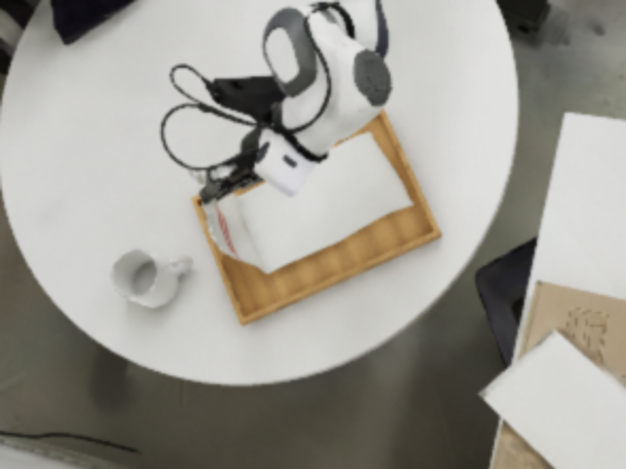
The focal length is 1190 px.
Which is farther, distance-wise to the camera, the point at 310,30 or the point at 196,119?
the point at 196,119

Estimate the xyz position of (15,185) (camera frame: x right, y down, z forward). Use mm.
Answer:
(-524, -86, 2064)

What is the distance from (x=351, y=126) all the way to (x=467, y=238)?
1.574 feet

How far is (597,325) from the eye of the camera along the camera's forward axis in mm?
1728

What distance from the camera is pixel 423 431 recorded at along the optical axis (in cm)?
256.5

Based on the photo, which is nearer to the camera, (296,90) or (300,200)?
(296,90)

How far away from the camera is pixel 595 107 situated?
2.623 meters

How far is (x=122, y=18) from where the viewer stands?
2084 millimetres

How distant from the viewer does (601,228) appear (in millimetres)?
1835

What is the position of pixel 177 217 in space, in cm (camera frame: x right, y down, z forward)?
(-22.9, -2.9, 198.6)

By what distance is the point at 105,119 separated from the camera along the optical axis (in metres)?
2.051

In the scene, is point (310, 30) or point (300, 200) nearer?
point (310, 30)

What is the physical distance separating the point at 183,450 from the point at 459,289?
71.5cm

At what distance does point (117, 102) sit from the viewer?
2052mm

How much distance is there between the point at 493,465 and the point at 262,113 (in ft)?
2.005

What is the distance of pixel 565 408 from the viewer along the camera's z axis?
5.557 feet

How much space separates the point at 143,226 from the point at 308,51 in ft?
2.144

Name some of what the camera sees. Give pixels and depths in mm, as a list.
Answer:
- white cloth [302, 230]: 1903 mm
